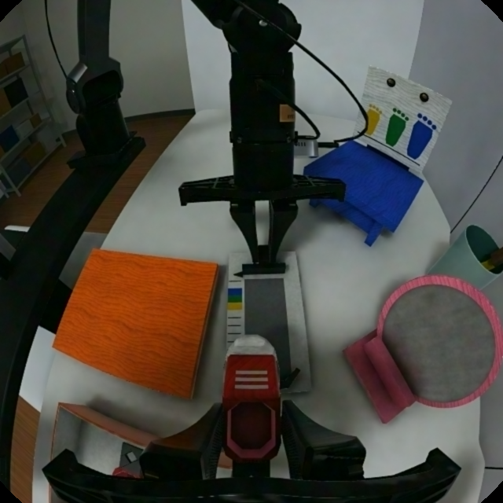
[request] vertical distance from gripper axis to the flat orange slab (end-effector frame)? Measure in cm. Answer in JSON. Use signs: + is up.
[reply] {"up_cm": 4}
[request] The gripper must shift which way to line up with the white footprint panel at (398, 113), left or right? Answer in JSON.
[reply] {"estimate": "right"}
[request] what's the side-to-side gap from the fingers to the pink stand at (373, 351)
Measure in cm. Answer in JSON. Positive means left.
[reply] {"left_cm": -12}
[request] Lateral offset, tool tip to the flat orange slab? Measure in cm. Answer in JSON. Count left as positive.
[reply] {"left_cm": 14}
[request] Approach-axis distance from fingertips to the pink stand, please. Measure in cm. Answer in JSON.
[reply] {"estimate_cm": 8}
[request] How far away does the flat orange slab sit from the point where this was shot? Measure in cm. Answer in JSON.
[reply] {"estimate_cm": 23}
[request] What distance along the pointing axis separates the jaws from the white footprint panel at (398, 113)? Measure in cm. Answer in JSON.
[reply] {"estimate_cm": 10}
